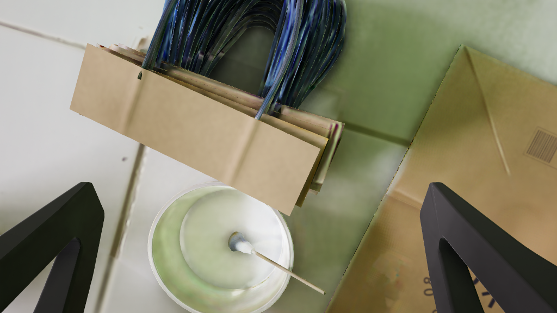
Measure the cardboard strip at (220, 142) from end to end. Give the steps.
True span ≈ 15.8 cm
Opposite edges: (78, 76), (305, 182)
Span in pixels = √((305 − 78)² + (182 − 76)²) = 251 px
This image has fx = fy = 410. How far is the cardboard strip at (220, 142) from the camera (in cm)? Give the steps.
Depth = focal length × true span ÷ span in pixels = 410 × 15.8 ÷ 251 = 25.8 cm
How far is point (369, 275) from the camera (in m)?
0.341
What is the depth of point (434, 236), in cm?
11.0
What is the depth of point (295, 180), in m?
0.249
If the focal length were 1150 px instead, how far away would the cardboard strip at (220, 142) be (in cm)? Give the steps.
Depth = focal length × true span ÷ span in pixels = 1150 × 15.8 ÷ 251 = 72.4 cm
